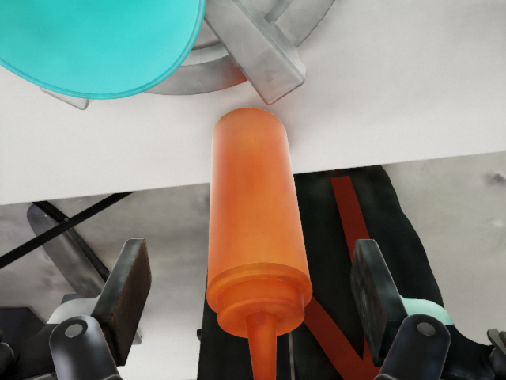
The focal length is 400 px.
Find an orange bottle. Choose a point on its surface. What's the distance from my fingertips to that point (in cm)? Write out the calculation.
Where the fingertips would meet: pixel (253, 246), depth ≈ 15.4 cm
Orange bottle: pixel (244, 195), depth ≈ 14.3 cm
Forward = object depth - fingertip depth = 14.3 - 15.4 = -1.1 cm
Right of the fingertips ≈ -0.3 cm
Down from the fingertips ≈ -2.0 cm
Total distance = √(forward² + right² + down²) = √((-1.1)² + (-0.3)² + (-2.0)²) = 2.3 cm
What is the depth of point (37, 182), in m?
0.214
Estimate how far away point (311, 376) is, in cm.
50.7
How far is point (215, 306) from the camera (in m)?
0.135
